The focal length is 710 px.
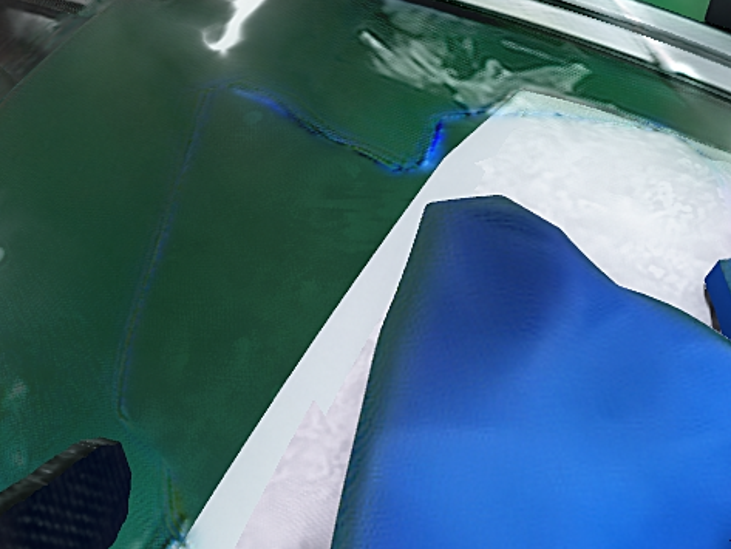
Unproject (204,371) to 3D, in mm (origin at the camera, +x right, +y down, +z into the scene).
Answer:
(-56, 32, 240)

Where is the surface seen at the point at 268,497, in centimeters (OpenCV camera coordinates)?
(-3.0, 6.5, 20.4)

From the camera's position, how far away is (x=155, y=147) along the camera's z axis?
30.4 centimetres

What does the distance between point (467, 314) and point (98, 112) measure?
22.8 cm

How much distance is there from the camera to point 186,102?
1.038 ft

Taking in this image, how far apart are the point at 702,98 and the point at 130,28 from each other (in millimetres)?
289

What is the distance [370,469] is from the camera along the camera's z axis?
18.3 cm

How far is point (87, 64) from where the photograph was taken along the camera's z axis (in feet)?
1.151

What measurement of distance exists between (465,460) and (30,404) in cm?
16.9

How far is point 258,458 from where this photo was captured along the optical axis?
8.49 inches

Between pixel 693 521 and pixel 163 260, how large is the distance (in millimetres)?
206

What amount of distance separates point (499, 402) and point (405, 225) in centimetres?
9.5

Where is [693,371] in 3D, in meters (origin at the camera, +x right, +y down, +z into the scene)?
(0.085, 0.025, 0.170)

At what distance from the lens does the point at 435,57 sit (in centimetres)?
30.5

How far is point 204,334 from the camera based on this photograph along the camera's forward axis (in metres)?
0.248

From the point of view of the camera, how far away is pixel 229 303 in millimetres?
253

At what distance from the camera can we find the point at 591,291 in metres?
0.186

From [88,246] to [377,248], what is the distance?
122 mm
